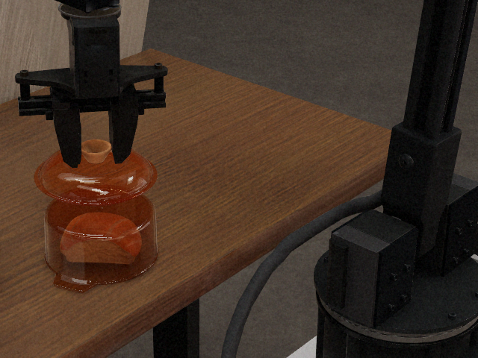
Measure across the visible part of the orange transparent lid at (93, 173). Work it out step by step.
Real size ≈ 8.8 cm
Edge pixels: (34, 173), (157, 173)
Size in the image = 157 - 34 = 123 px
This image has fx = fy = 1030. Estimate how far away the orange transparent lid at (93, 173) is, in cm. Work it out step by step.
Distance = focal length · real size / size in the image = 1030 · 8.8 / 123 = 73.7 cm
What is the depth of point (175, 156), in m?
0.916
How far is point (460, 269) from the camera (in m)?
0.594
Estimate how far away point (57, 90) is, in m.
0.691
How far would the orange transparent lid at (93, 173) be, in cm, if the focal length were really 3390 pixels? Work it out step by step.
Distance = focal length · real size / size in the image = 3390 · 8.8 / 123 = 242.5 cm
